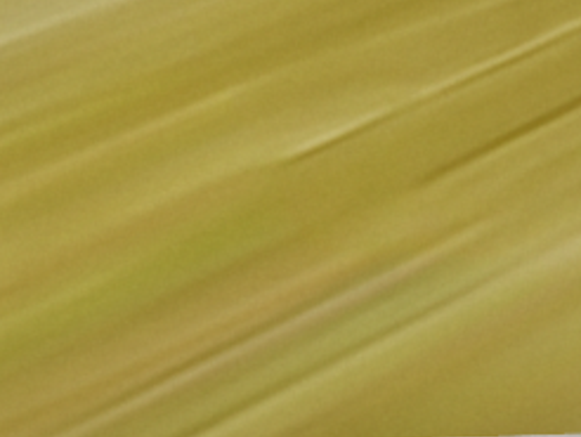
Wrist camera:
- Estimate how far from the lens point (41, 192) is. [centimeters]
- 26.6 cm
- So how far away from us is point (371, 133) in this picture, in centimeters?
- 28.0 cm
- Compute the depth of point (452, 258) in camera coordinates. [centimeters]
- 25.6 cm
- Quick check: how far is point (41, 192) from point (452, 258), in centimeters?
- 10.5 cm
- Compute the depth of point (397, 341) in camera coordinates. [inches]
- 9.5 in
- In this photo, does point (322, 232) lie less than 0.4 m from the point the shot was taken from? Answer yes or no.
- yes
